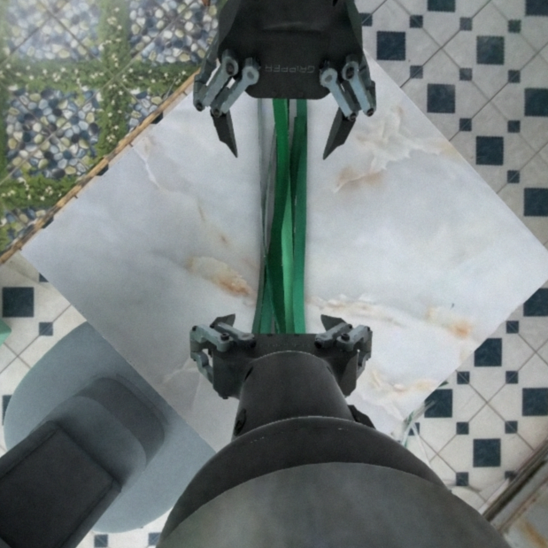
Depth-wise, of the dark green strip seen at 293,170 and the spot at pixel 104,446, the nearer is the dark green strip seen at 293,170.
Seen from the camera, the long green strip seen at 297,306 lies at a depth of 0.27 m.
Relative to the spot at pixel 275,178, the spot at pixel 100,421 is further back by 0.11 m.
